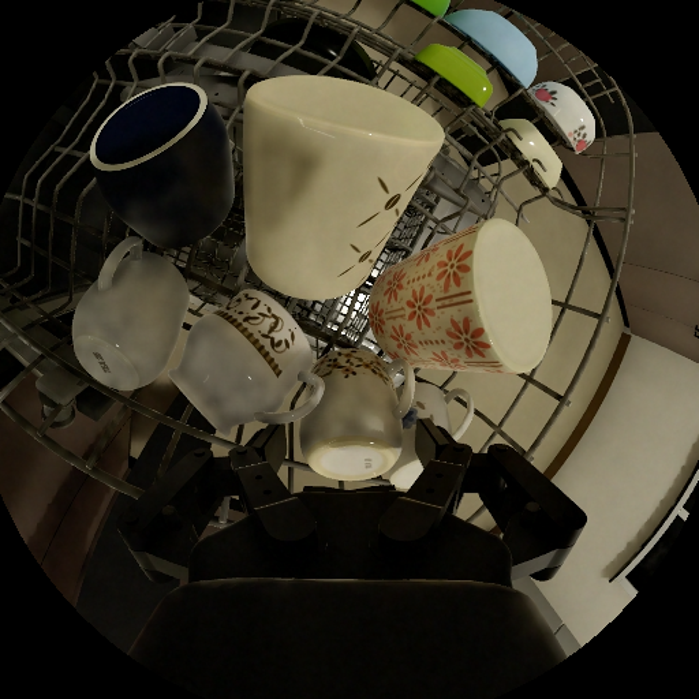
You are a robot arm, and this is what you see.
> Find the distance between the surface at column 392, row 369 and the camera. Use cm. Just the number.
16.6
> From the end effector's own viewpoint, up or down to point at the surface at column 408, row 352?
up
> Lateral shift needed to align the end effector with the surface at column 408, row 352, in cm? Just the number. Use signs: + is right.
3.5
